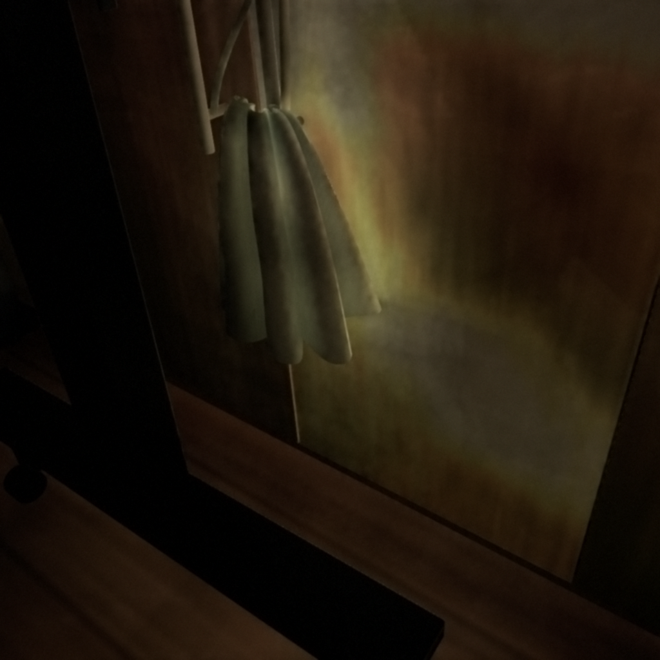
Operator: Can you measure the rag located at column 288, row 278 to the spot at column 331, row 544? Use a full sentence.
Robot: The Euclidean distance from the rag located at column 288, row 278 to the spot at column 331, row 544 measures 0.429 m.
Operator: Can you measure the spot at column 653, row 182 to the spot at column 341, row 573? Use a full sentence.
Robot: The Euclidean distance from the spot at column 653, row 182 to the spot at column 341, row 573 measures 0.409 m.
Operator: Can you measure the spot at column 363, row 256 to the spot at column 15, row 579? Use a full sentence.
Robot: The Euclidean distance from the spot at column 363, row 256 to the spot at column 15, row 579 measures 0.620 m.
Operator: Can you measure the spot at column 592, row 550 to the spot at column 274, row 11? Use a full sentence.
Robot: The Euclidean distance from the spot at column 592, row 550 to the spot at column 274, row 11 measures 0.561 m.
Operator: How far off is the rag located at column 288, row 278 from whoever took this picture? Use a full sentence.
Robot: The rag located at column 288, row 278 is at a depth of 0.549 m.
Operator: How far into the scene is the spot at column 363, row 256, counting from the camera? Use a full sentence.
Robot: The depth of the spot at column 363, row 256 is 0.591 m.
